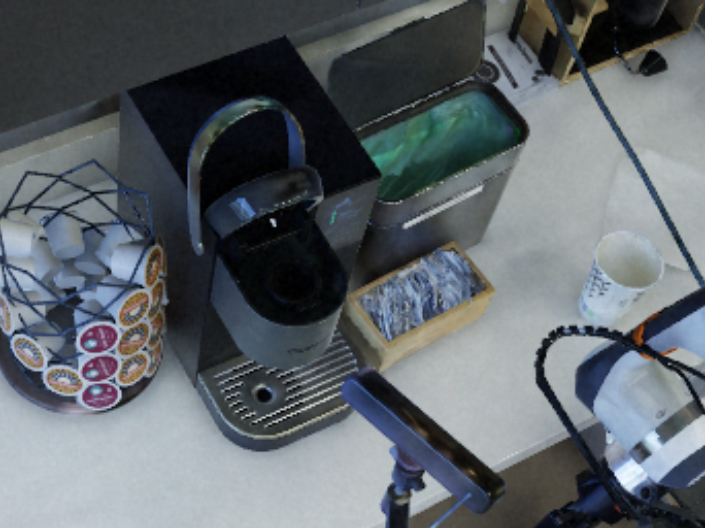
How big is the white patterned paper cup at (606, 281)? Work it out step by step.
True size ≈ 12.7 cm
Opposite edges: (579, 308), (650, 241)
Apparent size = √((650 − 579)² + (308 − 241)²) = 98 px
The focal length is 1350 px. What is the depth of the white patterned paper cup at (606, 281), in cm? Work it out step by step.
Distance = focal length × true size ÷ apparent size = 1350 × 12.7 ÷ 98 = 174.9 cm
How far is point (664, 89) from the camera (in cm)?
201.1
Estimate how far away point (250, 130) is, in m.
1.470
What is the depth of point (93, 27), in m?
1.045
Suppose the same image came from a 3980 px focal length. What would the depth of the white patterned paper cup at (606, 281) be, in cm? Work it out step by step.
Distance = focal length × true size ÷ apparent size = 3980 × 12.7 ÷ 98 = 515.8 cm
